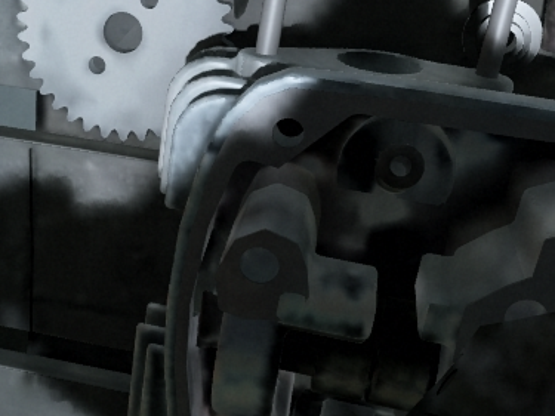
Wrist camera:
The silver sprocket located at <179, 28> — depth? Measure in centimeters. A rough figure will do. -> 26cm
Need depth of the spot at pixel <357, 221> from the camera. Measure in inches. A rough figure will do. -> 9in
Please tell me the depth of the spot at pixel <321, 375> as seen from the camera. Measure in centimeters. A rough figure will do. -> 20cm
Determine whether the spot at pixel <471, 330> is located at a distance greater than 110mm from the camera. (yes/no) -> yes
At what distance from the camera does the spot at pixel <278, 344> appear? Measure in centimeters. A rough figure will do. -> 19cm
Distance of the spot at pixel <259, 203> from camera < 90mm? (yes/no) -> no
